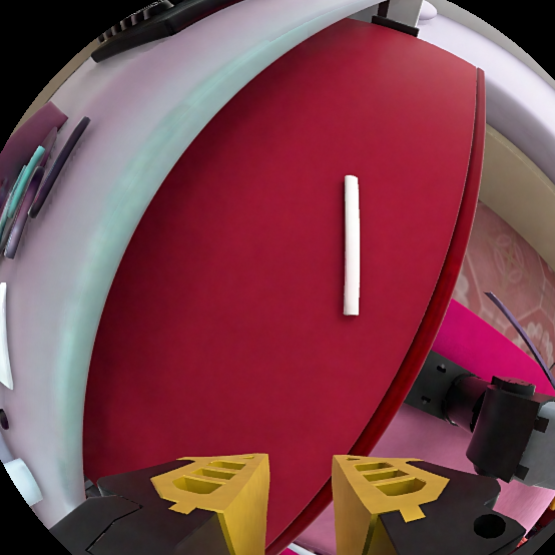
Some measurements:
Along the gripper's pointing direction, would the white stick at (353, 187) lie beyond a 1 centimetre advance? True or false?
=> true
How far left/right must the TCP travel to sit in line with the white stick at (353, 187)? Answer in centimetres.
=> Relative to the jaws, the side-to-side position of the white stick at (353, 187) is 2.9 centimetres right.
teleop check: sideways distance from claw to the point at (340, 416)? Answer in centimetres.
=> I need to move sideways to line up with the point at (340, 416), and the move is 2.1 centimetres right.
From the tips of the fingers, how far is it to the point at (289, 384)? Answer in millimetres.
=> The distance from the fingertips to the point at (289, 384) is 46 millimetres.
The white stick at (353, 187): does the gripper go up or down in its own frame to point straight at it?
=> In the end effector's frame, the vertical direction toward the white stick at (353, 187) is up.
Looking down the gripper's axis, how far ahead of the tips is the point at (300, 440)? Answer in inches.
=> The approach-axis offset between the TCP and the point at (300, 440) is 1.3 inches.
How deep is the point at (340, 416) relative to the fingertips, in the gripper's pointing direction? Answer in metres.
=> Along the gripper's pointing direction, the point at (340, 416) lies ahead of the fingertips by 0.032 metres.
